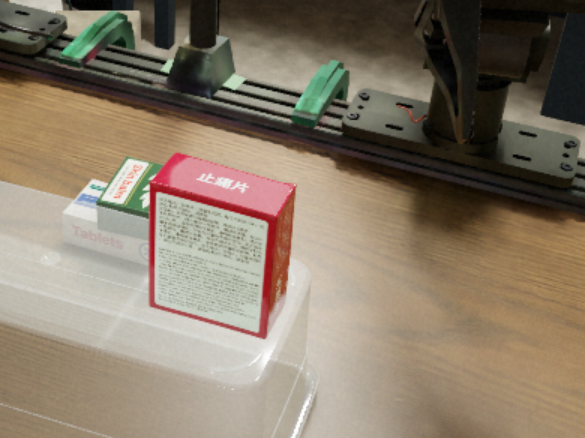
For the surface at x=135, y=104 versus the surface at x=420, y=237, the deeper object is the surface at x=135, y=104.
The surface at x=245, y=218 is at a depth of 46.9cm.
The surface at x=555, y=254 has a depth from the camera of 75.6cm.
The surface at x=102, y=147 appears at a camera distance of 82.4cm.
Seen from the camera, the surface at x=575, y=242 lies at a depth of 77.1cm.
